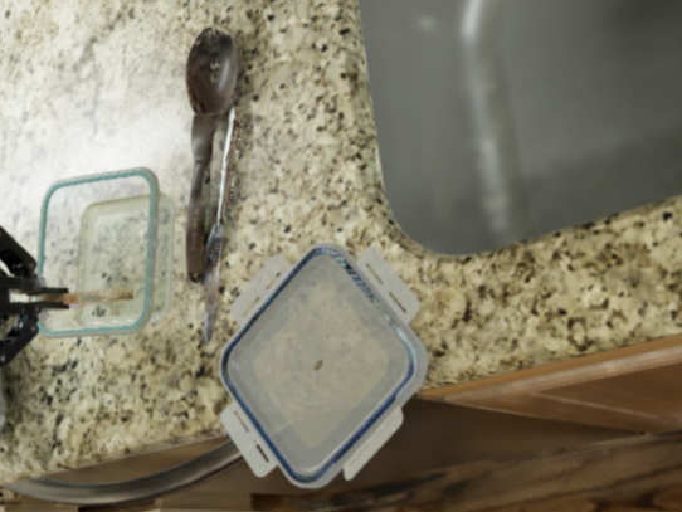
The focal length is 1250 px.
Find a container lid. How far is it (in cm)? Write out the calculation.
Location: (266, 396)
Edges: (323, 243), (323, 485)
Apparent size = 485 - 243 = 242 px
Actual size ~ 21.6 cm
Depth = focal length * actual size / apparent size = 1250 * 21.6 / 242 = 111.6 cm
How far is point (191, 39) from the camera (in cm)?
128.4
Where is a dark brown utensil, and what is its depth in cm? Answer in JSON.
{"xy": [215, 68], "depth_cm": 125.0}
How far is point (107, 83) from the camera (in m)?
1.356
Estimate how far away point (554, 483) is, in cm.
191.9
